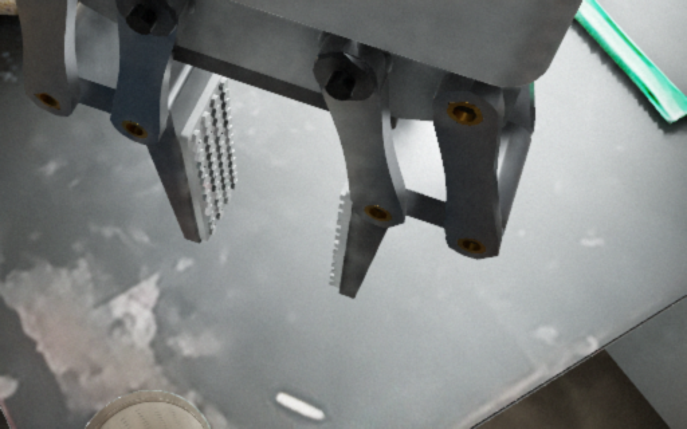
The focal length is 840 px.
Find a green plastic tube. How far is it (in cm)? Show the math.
Location: (613, 40)
Endpoints: (622, 68), (642, 51)
Apparent size = sqrt((642 - 622)**2 + (68 - 51)**2) = 26 px
Actual size ~ 1.2 cm
Distance from the camera = focal length * actual size / apparent size = 840 * 1.2 / 26 = 38.8 cm
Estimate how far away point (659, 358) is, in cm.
103.8
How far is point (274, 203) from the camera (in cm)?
32.2
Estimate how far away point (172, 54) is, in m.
0.151
